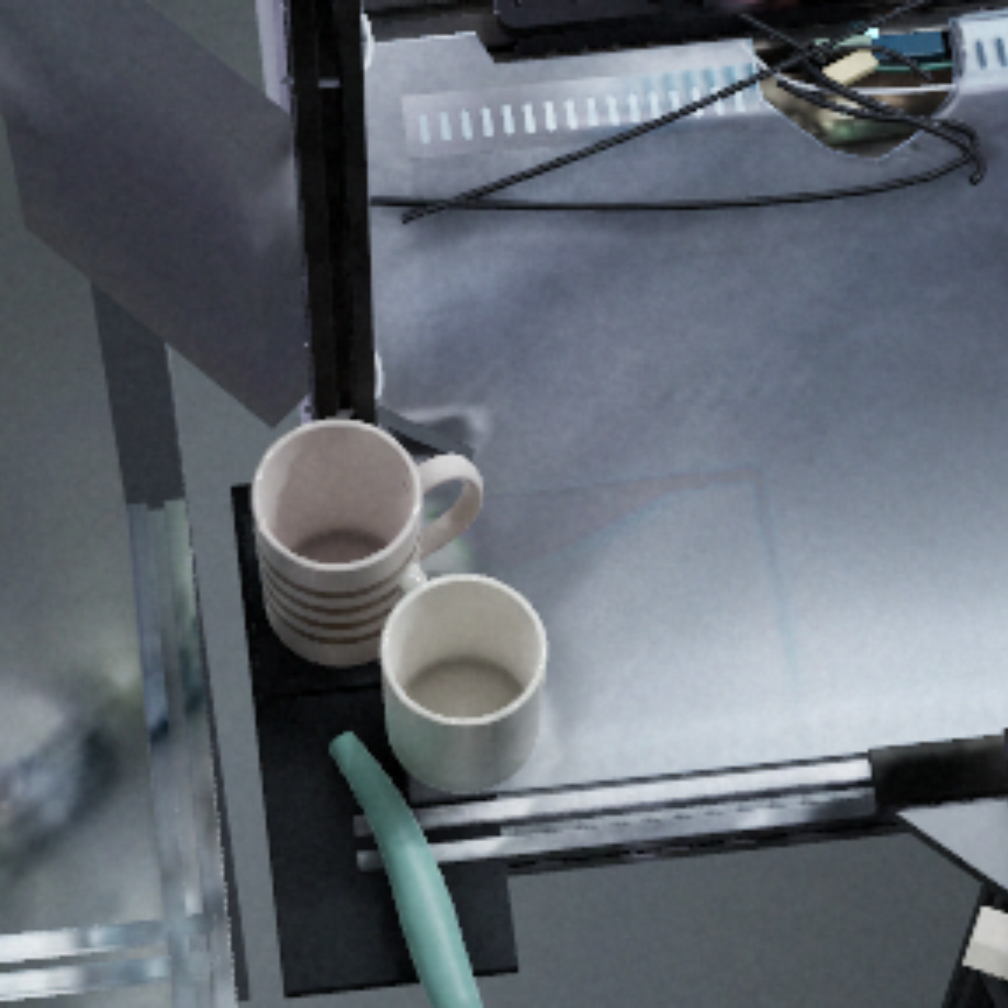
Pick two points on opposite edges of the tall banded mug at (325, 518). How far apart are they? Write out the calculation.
Actual span ≈ 8.5 cm
Edges: (255, 470), (405, 573)
Apparent span = √((405 - 255)² + (573 - 470)²) = 182 px
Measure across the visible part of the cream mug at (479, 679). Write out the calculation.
Actual span ≈ 7.6 cm
Edges: (381, 679), (546, 679)
Apparent span = 546 - 381 = 165 px
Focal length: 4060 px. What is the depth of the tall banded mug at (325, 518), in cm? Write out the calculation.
Distance from the camera = focal length · actual span / apparent span = 4060 · 8.5 / 182 = 189.6 cm
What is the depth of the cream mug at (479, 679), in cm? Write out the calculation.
Distance from the camera = focal length · actual span / apparent span = 4060 · 7.6 / 165 = 187.0 cm
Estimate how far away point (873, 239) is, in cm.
208.6
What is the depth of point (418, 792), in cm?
195.5
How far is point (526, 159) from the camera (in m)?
2.110
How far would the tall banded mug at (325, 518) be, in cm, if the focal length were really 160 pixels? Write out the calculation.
Distance from the camera = focal length · actual span / apparent span = 160 · 8.5 / 182 = 7.5 cm
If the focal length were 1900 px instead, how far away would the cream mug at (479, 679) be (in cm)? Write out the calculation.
Distance from the camera = focal length · actual span / apparent span = 1900 · 7.6 / 165 = 87.5 cm
